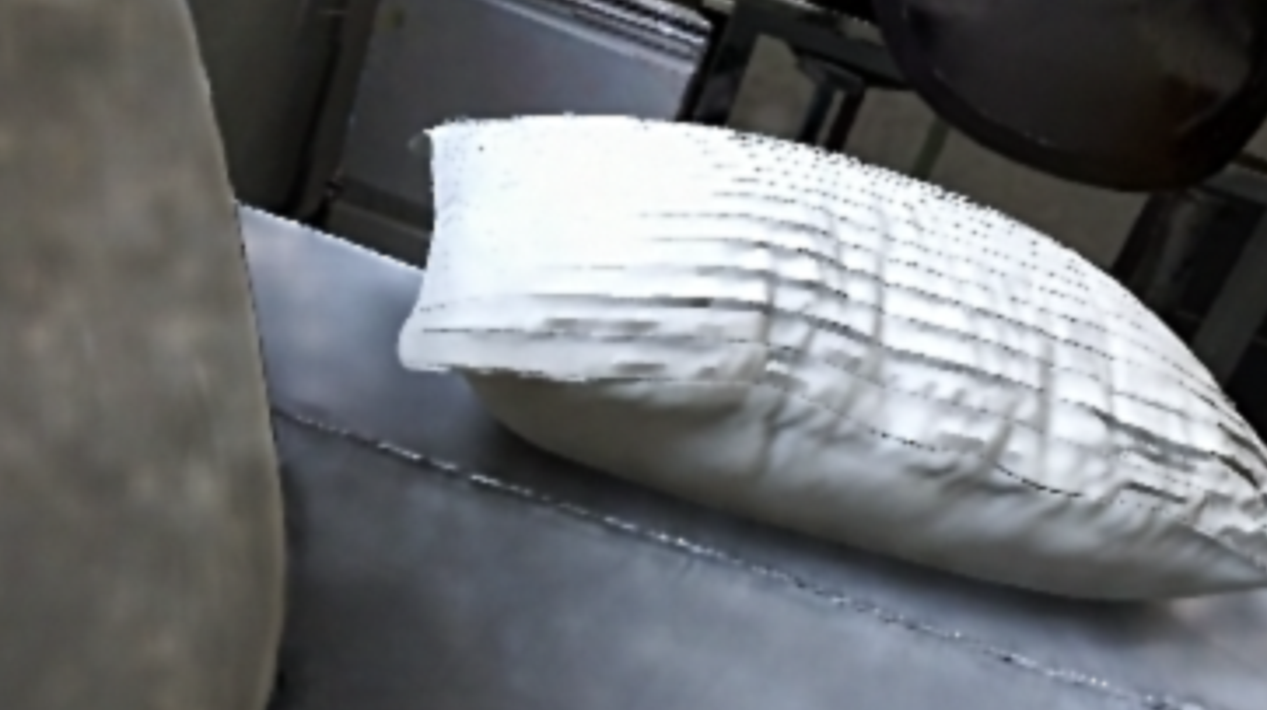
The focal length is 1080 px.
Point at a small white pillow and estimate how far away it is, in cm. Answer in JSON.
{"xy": [925, 365], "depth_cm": 43.0}
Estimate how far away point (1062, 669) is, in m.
0.45
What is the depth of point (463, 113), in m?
1.31
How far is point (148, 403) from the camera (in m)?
0.27
